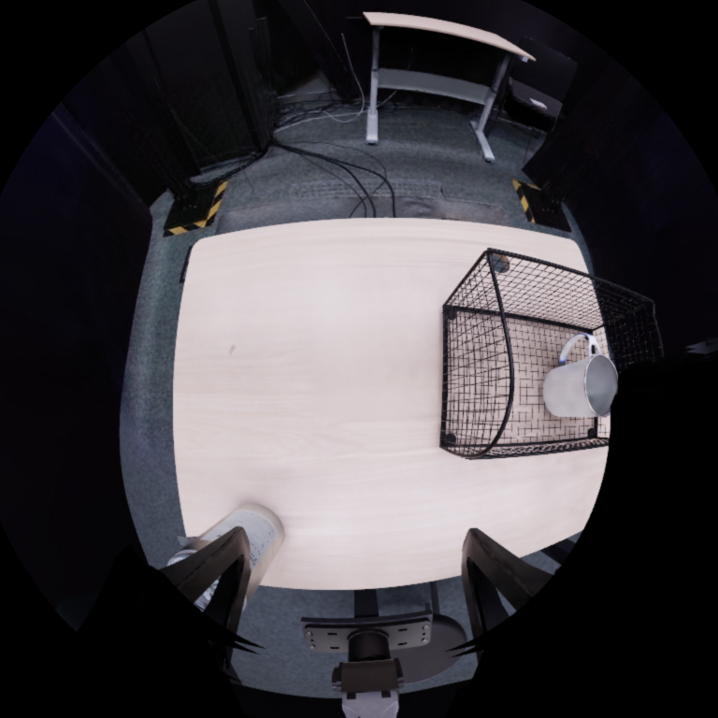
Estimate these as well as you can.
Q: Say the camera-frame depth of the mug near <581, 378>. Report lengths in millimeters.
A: approximately 269 mm
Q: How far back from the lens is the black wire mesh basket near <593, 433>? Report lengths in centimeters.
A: approximately 34.7 cm
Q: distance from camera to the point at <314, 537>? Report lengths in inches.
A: approximately 12.8 in
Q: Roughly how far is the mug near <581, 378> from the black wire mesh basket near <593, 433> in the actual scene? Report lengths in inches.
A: approximately 7.4 in
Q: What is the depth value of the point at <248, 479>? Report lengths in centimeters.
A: approximately 34.0 cm
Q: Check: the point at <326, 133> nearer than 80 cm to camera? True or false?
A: false
